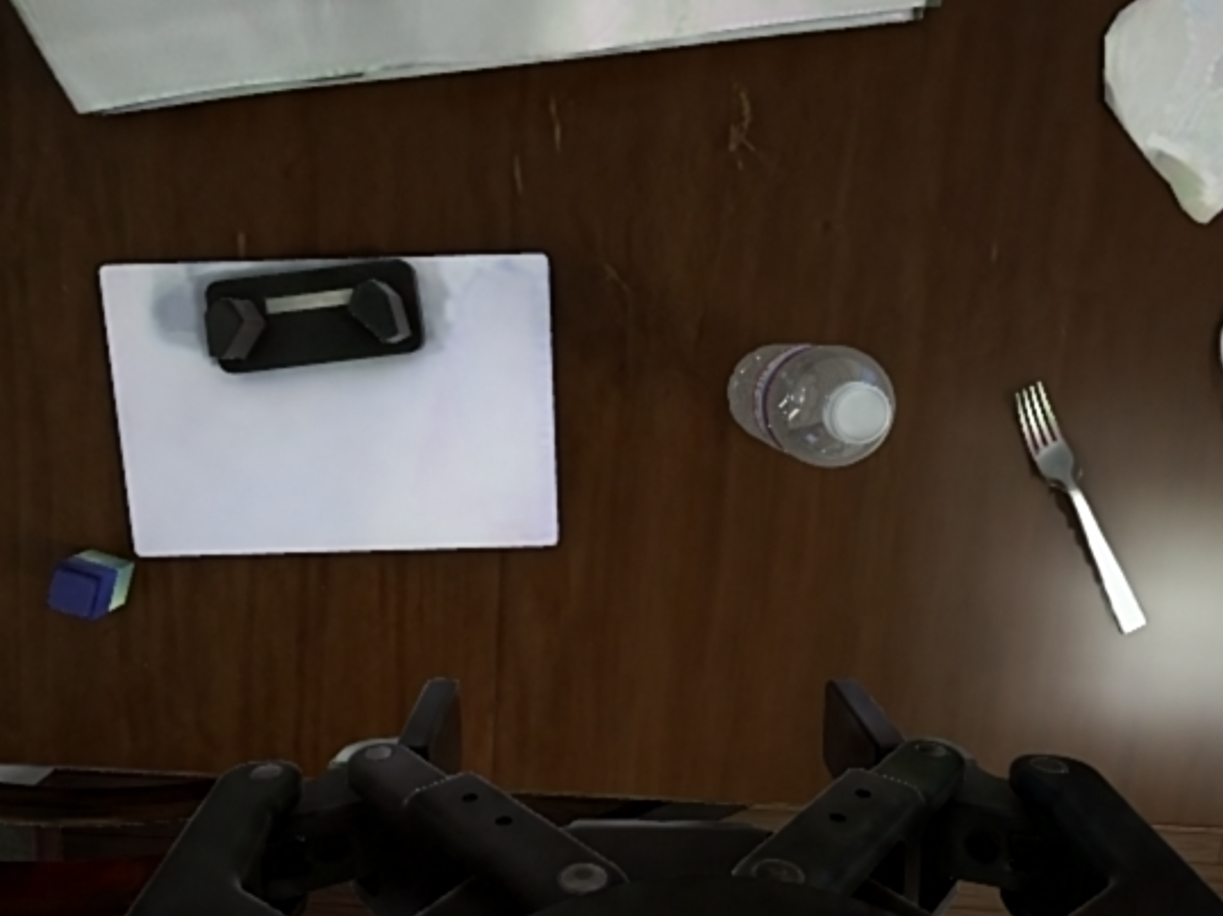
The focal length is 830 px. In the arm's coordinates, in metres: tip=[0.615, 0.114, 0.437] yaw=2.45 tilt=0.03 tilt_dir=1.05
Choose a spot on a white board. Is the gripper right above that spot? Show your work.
White board: at (378, 439)
Going straight down, the gripper lands at: (610, 473)
Gap right in the image ≈ -0.160 m
Gap up in the image ≈ 0.025 m
Image right, in the arm's axes = (cos(yaw), sin(yaw)) = (cos(2.45), sin(2.45)) = (-0.770, 0.638)
Image up, in the arm's axes = (-sin(yaw), cos(yaw)) = (-0.638, -0.770)
Move = gap right × image right + gap up × image up = -0.160 × (-0.770, 0.638) + 0.025 × (-0.638, -0.770) = (0.107, -0.121) m
New position = tip + move = (0.615, 0.114) + (0.107, -0.121) = (0.722, -0.007) m
Length of the move = √(0.107² + (-0.121)²) = 0.162 m
Lined up (within 0.02 m)? 0.162 ≥ 0.02, so no
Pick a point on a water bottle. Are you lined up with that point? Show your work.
Water bottle: at (780, 394)
Going straight down, the gripper lands at: (610, 473)
Gap right in the image ≈ 0.084 m
Gap up in the image ≈ 0.063 m
Image right, in the arm's axes = (cos(yaw), sin(yaw)) = (cos(2.45), sin(2.45)) = (-0.770, 0.638)
Image up, in the arm's axes = (-sin(yaw), cos(yaw)) = (-0.638, -0.770)
Move = gap right × image right + gap up × image up = 0.084 × (-0.770, 0.638) + 0.063 × (-0.638, -0.770) = (-0.105, 0.005) m
New position = tip + move = (0.615, 0.114) + (-0.105, 0.005) = (0.510, 0.119) m
Length of the move = √((-0.105)² + 0.005²) = 0.105 m
Lined up (within 0.02 m)? 0.105 ≥ 0.02, so no
